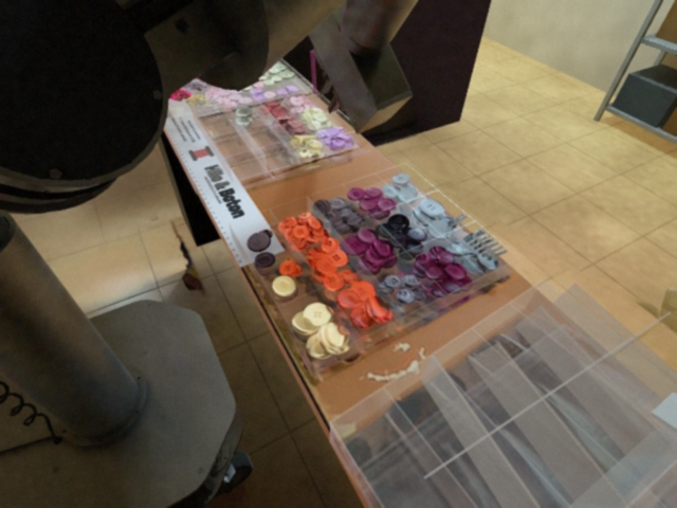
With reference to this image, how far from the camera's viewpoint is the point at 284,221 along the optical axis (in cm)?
46.1

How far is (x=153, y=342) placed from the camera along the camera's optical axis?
1.093 meters

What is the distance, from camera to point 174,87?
0.513ft

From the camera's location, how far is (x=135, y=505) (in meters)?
0.833

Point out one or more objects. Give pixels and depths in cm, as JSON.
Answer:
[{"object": "clear organizer tray", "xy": [217, 149], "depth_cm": 53.8}]

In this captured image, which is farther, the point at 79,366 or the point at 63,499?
the point at 63,499

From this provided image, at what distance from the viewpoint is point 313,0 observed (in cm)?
17.6

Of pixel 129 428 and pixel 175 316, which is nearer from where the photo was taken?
pixel 129 428

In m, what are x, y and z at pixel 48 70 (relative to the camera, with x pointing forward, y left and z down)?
(0.129, 0.092, -0.058)

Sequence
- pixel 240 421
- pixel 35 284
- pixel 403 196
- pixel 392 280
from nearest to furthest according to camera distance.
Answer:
pixel 392 280 → pixel 403 196 → pixel 35 284 → pixel 240 421

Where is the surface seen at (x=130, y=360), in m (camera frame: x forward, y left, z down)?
(1.055, 0.542, 0.277)

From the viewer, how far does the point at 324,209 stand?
47.2 centimetres

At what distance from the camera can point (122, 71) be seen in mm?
143

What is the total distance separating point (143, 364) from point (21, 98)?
106.4 cm

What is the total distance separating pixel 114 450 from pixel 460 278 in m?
0.898

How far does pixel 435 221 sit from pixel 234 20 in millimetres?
343

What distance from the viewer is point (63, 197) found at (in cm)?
15.9

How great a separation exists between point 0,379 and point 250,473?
0.689 meters
